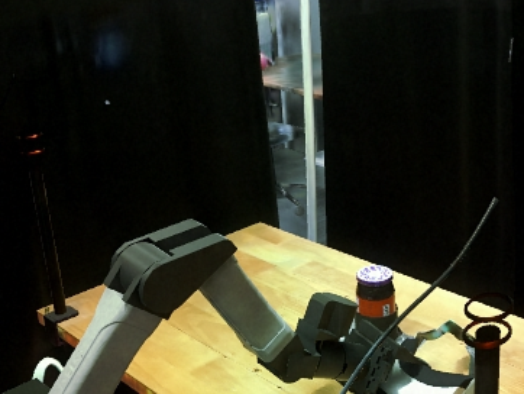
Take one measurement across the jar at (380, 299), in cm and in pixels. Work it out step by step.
Real size ≈ 7.0 cm
Edges: (356, 299), (395, 299)
Size in the image = 395 - 356 = 39 px
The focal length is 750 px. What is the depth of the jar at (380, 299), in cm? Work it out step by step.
Distance = focal length · real size / size in the image = 750 · 7.0 / 39 = 134.6 cm
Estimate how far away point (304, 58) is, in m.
2.16
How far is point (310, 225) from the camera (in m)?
2.33
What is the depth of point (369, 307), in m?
1.34
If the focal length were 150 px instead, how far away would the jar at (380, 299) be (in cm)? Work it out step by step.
Distance = focal length · real size / size in the image = 150 · 7.0 / 39 = 26.9 cm
